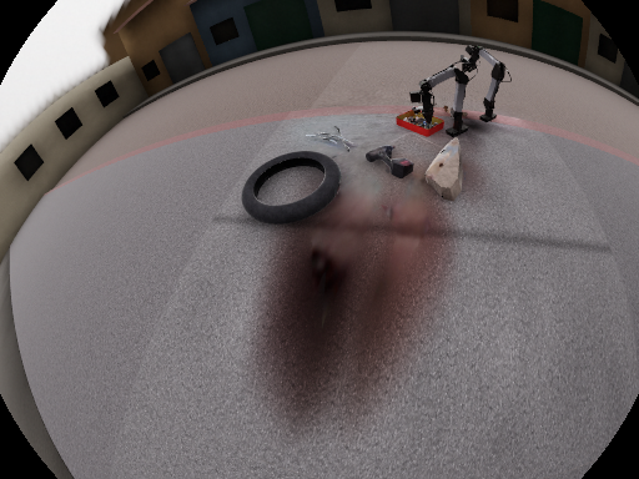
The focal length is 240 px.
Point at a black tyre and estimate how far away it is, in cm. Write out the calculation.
Location: (331, 182)
Edge pixels: (245, 210), (337, 164)
Size in pixels = √((337 - 245)² + (210 - 164)²) = 103 px
Actual size ≈ 50.7 cm
Depth = focal length · actual size / size in pixels = 240 · 50.7 / 103 = 118.1 cm
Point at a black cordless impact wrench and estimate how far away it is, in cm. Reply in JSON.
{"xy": [397, 166], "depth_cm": 112.6}
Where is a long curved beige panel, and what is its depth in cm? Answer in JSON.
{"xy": [437, 174], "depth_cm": 103.7}
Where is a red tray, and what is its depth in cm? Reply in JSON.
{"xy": [413, 129], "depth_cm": 140.6}
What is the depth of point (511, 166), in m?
1.072
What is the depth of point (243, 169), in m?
1.525
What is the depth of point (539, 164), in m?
1.042
